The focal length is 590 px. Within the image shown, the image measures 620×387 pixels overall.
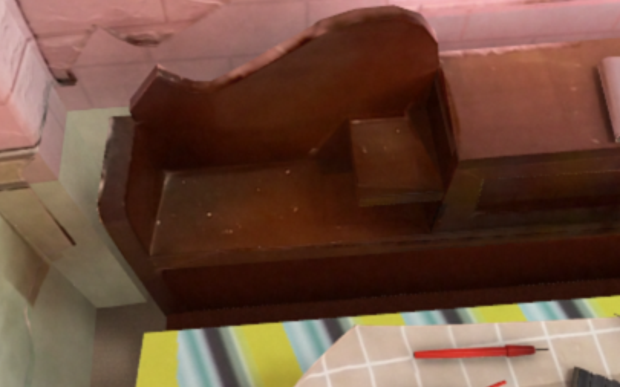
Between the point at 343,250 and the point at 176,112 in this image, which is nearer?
the point at 176,112

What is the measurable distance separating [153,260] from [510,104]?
0.444 metres

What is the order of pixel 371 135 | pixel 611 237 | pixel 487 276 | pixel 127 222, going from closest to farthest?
pixel 127 222 < pixel 371 135 < pixel 611 237 < pixel 487 276

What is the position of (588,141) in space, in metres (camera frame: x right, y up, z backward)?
(0.272, 0.051, -0.583)

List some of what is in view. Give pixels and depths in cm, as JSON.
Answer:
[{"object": "red test probe", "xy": [498, 352], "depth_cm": 47.8}]

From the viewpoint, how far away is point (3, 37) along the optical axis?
681mm

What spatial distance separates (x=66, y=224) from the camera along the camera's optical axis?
91.6 centimetres

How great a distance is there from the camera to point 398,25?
1.879 ft

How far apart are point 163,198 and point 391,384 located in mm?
393

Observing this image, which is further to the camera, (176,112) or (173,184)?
(173,184)

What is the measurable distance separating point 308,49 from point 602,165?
32.2 centimetres

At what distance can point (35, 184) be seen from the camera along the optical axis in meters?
0.810

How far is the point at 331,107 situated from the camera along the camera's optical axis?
2.215ft

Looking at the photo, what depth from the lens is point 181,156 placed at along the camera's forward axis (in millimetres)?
734

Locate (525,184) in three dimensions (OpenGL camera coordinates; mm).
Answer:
(239, 10, -659)

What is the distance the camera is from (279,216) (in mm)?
726

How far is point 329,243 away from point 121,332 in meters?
0.696

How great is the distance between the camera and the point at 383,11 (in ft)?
1.868
